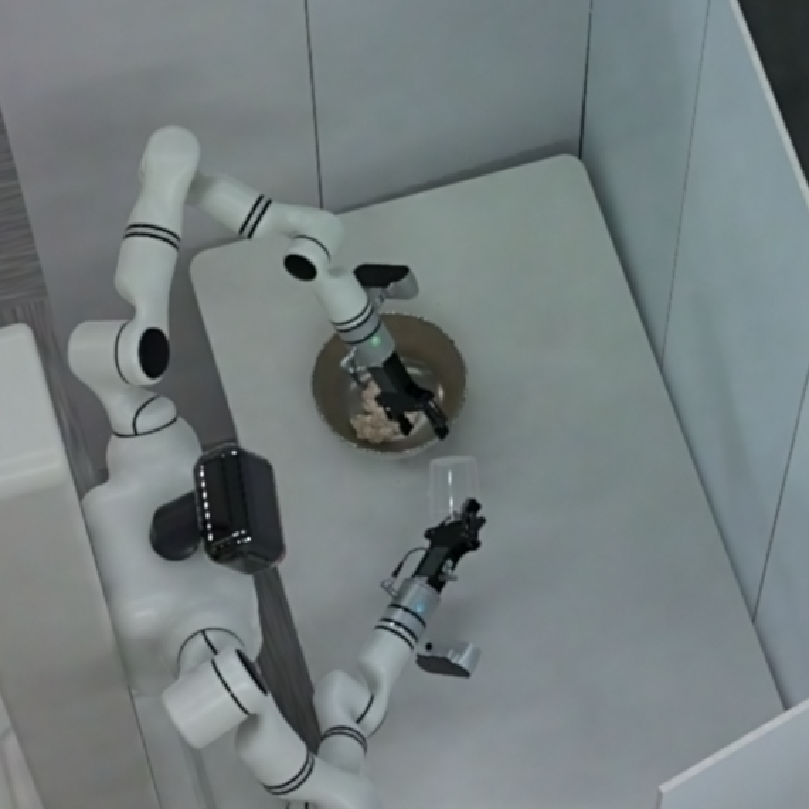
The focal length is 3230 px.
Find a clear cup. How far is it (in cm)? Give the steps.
Pixel: (458, 490)
Edges: (454, 456), (454, 519)
Apparent size = 519 - 456 = 63 px
Real size ~ 8.6 cm
Depth = focal length * real size / apparent size = 3230 * 8.6 / 63 = 440.9 cm
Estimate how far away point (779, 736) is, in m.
3.294
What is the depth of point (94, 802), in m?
4.431
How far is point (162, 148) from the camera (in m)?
4.050
